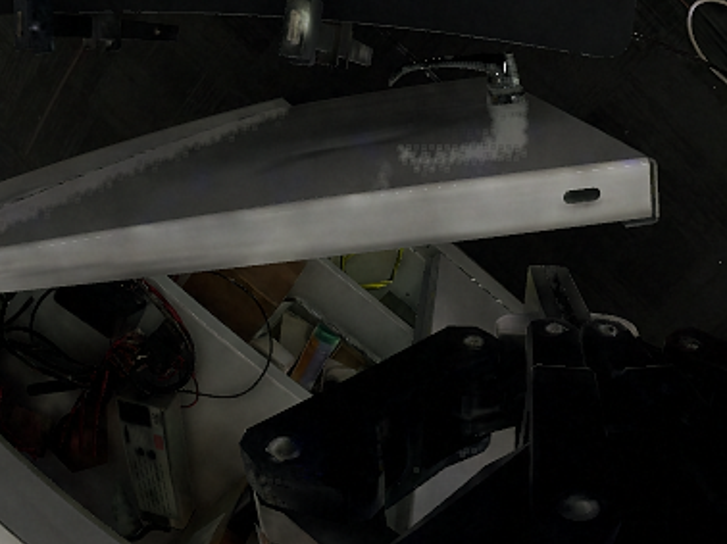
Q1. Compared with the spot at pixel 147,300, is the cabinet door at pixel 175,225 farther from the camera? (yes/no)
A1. No

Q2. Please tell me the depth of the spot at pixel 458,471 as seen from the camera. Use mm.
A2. 589 mm

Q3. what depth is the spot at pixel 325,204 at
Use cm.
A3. 20.2 cm

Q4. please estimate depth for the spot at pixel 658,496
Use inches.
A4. 2.9 in

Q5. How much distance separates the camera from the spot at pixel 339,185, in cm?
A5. 22.0 cm

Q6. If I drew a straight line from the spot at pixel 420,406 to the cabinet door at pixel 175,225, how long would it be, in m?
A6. 0.144 m

